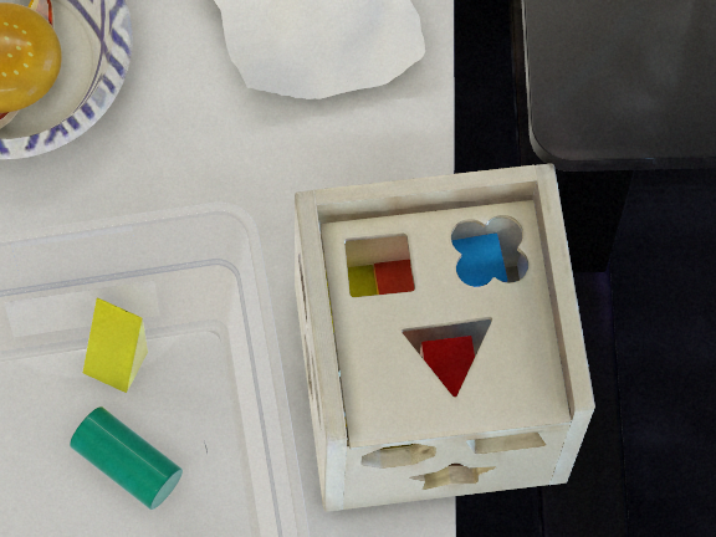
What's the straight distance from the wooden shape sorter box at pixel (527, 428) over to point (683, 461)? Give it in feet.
Around 3 feet, point to point.
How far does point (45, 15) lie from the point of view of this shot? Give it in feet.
Somewhere near 5 feet.
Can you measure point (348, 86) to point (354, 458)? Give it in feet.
Approximately 1 foot.
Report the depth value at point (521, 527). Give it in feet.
It's roughly 7 feet from the lens.
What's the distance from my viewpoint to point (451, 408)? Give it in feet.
The depth is 4 feet.
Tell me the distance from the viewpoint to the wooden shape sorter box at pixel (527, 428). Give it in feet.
It's 4 feet away.
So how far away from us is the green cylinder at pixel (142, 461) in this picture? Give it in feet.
I'd estimate 4 feet.
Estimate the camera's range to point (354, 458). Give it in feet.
4 feet from the camera.
